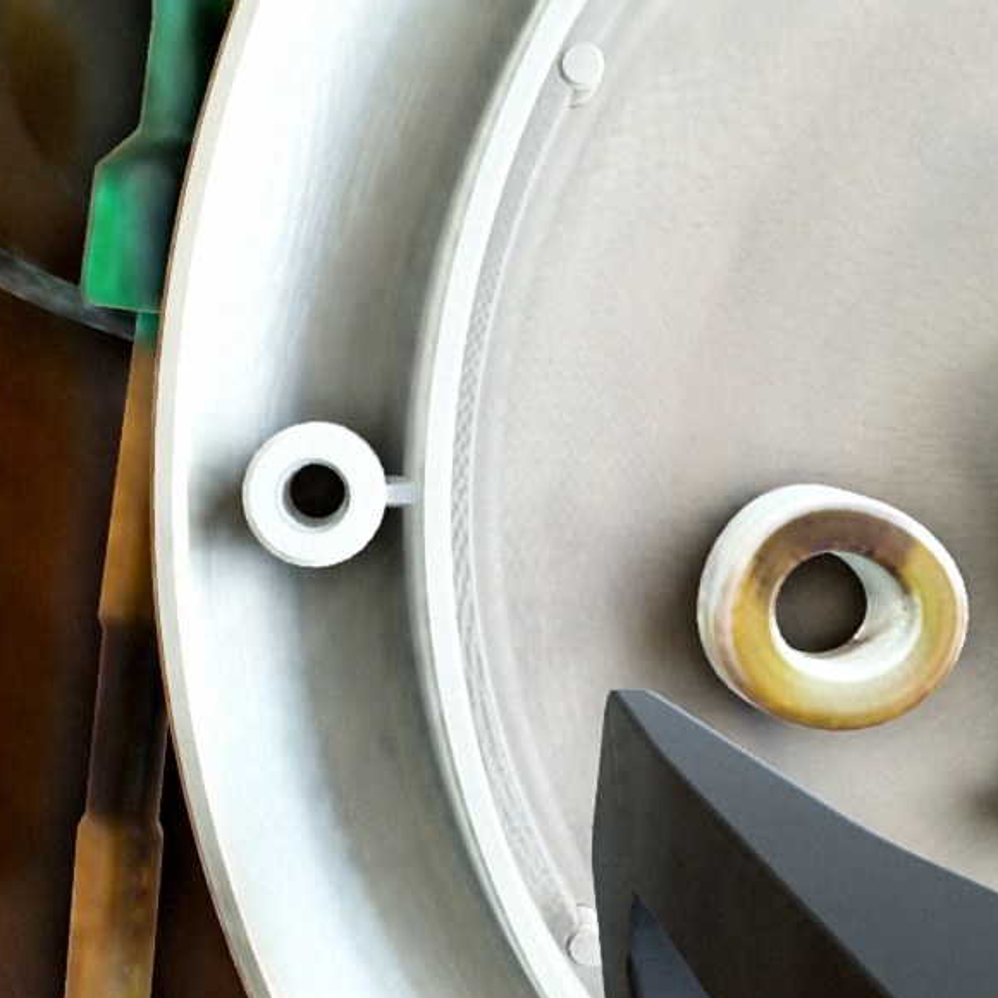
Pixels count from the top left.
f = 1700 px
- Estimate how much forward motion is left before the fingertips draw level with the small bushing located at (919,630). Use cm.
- Approx. 2.9 cm.
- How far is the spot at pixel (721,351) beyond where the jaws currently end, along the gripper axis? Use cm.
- Around 4.9 cm to go.
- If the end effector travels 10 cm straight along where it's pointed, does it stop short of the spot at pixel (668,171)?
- nope
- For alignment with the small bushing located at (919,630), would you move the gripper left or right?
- Pretty sure it's right.
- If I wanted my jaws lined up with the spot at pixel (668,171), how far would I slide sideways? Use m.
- Approximately 0.033 m right.
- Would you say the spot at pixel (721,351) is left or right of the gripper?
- Right, I think.
